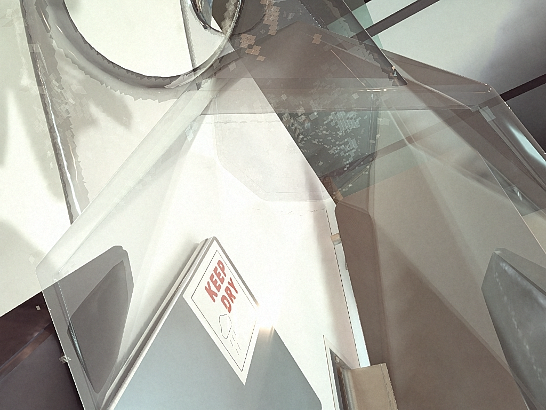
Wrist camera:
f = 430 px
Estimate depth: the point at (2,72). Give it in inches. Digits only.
10.9

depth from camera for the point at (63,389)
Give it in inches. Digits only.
2.5

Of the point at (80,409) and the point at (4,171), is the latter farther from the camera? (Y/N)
Y

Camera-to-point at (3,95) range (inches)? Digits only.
10.6

